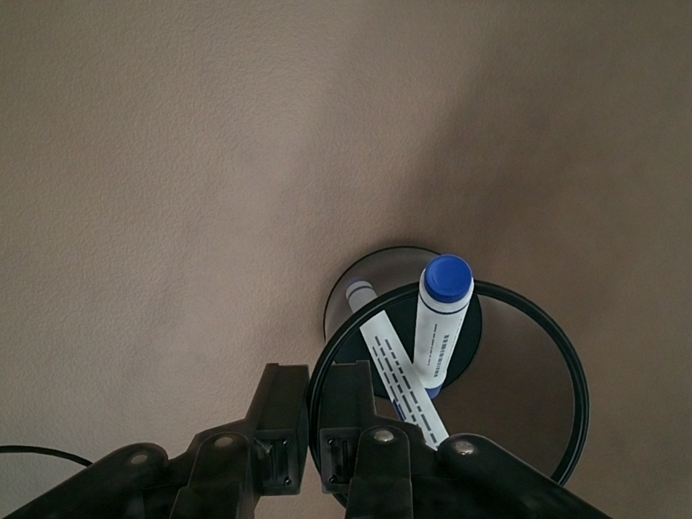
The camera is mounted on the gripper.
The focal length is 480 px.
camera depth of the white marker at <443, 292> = 114 mm
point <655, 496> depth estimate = 264 mm
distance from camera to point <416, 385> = 185 mm
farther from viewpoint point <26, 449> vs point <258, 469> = Point <258, 469>
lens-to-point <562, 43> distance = 226 mm
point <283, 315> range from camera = 247 mm
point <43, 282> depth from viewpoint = 244 mm
